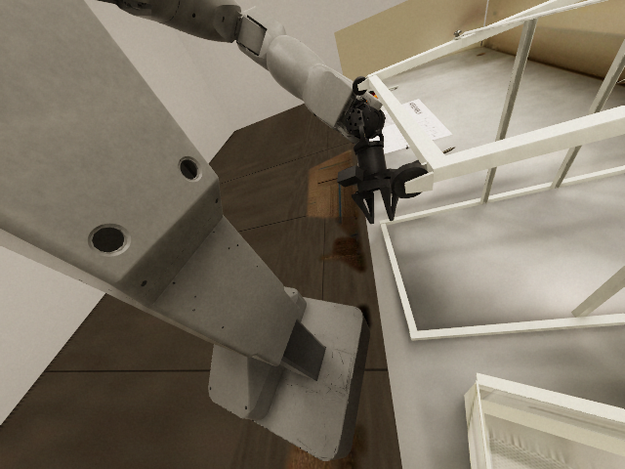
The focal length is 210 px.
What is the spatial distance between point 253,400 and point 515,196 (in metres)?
0.952

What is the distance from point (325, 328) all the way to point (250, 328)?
53.4 cm

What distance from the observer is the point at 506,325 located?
32.2 cm

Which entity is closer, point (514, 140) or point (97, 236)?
point (514, 140)

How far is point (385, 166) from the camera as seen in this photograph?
0.444 metres

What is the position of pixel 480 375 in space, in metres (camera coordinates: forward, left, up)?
(0.231, -0.183, -0.153)

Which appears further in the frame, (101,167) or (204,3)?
(204,3)

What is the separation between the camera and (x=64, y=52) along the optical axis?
179 millimetres

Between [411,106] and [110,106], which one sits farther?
[411,106]

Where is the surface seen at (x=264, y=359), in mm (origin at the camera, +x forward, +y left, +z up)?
(511, 116, -299)

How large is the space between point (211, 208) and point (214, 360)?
0.731 meters

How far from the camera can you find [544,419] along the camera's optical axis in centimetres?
25.8

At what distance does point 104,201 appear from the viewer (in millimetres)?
203

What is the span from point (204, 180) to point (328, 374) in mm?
819

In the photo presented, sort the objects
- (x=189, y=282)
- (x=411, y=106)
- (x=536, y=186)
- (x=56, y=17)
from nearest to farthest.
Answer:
(x=56, y=17), (x=189, y=282), (x=536, y=186), (x=411, y=106)

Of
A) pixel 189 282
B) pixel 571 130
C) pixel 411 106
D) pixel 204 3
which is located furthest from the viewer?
pixel 411 106

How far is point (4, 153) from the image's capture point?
15.5 cm

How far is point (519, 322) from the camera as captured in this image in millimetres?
319

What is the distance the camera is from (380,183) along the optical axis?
0.425 m

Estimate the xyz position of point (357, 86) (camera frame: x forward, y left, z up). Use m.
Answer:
(0.337, -0.072, 0.235)

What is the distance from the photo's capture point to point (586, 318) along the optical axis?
0.297 metres

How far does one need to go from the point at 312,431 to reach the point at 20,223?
2.903 feet

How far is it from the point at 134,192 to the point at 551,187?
73.3cm
